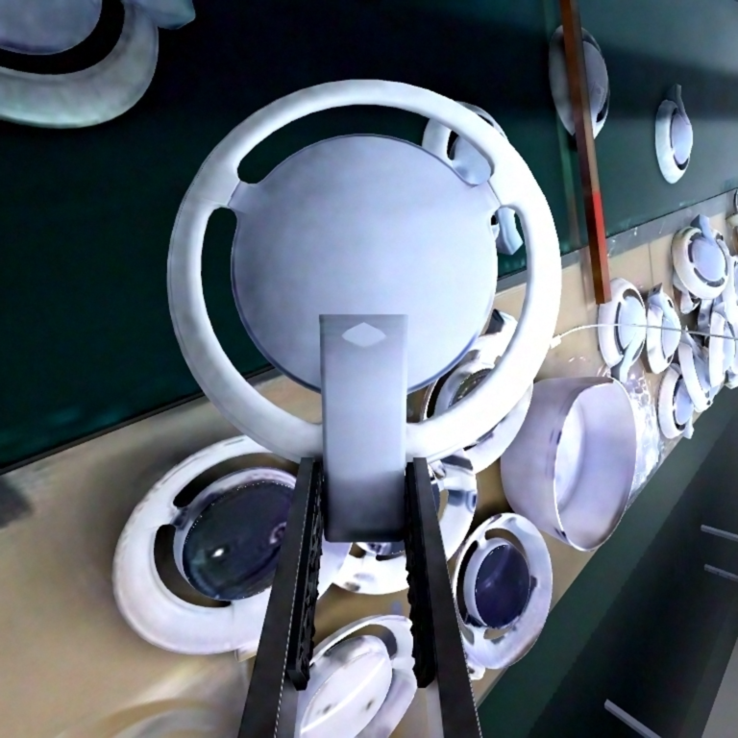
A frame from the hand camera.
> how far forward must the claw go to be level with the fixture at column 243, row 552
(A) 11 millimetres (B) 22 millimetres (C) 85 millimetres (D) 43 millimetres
(B)
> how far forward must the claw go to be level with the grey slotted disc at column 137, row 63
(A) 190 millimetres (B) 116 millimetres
(A)
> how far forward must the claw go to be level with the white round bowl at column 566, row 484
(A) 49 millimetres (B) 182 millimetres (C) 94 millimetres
(B)
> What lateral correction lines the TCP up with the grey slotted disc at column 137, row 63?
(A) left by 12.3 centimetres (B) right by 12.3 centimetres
(A)
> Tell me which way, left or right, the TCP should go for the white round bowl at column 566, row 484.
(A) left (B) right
(B)
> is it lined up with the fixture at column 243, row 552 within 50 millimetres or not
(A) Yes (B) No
(B)
